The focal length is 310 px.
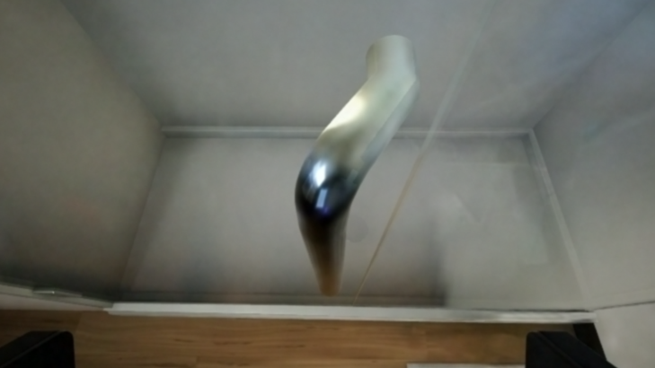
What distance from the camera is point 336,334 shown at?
106.3 centimetres

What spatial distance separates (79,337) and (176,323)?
1.087ft

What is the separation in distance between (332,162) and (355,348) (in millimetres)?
1113

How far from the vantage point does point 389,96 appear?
0.316 feet

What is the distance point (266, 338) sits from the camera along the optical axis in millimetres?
1063

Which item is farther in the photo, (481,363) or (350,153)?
(481,363)

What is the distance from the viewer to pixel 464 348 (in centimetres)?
103.2

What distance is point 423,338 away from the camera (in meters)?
1.049

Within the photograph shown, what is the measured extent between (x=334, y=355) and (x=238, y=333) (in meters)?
0.341

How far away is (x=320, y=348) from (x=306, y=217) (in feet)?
3.593

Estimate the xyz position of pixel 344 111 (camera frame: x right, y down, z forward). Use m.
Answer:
(0.005, -0.023, 0.095)

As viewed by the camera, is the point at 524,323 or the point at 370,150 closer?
the point at 370,150

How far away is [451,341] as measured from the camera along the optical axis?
1043mm

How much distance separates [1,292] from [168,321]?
0.508m

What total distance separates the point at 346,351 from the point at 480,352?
451 millimetres

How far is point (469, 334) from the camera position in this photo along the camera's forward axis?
1.051 meters

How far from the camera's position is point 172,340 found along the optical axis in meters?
1.068

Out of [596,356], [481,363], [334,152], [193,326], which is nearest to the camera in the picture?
[596,356]

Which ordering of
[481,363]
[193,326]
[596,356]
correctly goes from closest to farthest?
[596,356] < [481,363] < [193,326]

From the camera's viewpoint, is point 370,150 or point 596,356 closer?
point 596,356

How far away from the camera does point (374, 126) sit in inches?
3.58

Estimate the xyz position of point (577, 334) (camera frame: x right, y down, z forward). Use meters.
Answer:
(0.853, 0.511, 1.035)

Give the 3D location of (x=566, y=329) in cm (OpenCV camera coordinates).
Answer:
(82.7, 50.2, 104.9)
